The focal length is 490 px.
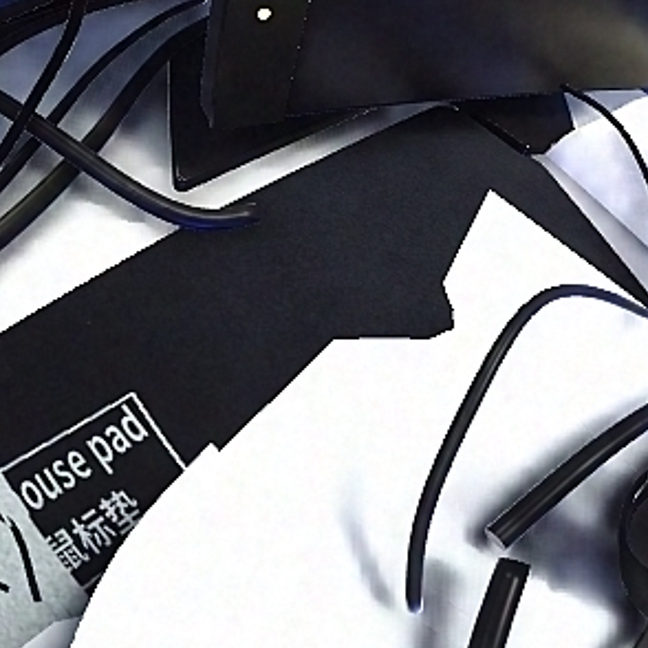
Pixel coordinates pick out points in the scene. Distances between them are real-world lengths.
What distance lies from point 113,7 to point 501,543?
0.256 metres

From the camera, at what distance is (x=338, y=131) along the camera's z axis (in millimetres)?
175

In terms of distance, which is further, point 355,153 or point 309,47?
point 355,153

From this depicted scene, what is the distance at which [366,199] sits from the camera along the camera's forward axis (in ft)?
0.510

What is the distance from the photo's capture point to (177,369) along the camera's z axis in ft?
0.369

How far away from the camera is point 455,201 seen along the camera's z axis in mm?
164

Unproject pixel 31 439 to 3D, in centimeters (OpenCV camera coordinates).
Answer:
(-6.4, 2.9, 9.5)

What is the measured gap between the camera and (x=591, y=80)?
0.606 ft

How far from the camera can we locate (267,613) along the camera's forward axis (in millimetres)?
87

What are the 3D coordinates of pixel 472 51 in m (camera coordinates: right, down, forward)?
(0.047, -0.088, 0.137)

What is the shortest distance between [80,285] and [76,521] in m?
0.057

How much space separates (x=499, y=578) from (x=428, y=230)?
108mm

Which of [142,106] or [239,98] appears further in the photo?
[142,106]

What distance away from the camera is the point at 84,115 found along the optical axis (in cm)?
14.9

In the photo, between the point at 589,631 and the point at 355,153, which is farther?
the point at 355,153

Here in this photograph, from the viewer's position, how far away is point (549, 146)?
194mm
